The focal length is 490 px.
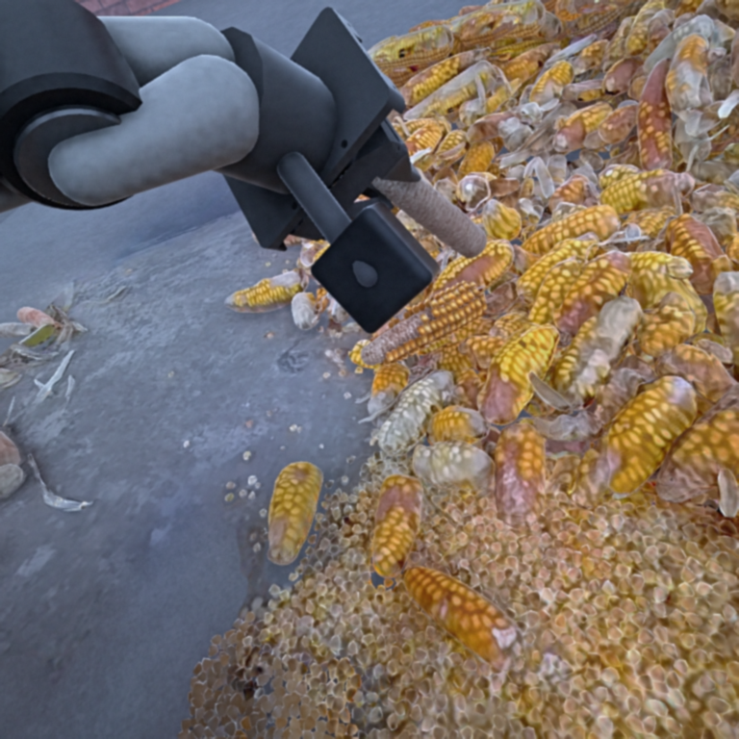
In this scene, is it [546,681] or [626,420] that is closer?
[546,681]

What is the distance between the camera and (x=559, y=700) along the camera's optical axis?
0.863ft

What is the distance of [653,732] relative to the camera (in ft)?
0.808

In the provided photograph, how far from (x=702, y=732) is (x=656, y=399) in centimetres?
17.0

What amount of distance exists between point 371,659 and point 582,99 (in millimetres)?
619

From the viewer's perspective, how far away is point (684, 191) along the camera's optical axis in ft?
1.415

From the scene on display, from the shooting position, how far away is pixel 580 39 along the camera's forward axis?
23.86 inches

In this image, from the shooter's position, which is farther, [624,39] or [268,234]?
[624,39]

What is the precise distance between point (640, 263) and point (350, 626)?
32.5 centimetres

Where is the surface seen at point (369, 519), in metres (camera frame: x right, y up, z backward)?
(0.000, -0.116, -0.378)

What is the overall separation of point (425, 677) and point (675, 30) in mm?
617

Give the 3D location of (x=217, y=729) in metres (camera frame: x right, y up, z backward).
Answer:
(-0.097, -0.230, -0.311)

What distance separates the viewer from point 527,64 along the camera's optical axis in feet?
2.006

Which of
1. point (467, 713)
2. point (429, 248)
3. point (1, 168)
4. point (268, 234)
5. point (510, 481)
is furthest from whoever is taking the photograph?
point (429, 248)

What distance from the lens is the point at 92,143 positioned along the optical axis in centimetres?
16.3

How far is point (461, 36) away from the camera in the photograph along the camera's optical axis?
610 millimetres

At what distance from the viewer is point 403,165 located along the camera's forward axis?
0.260 m
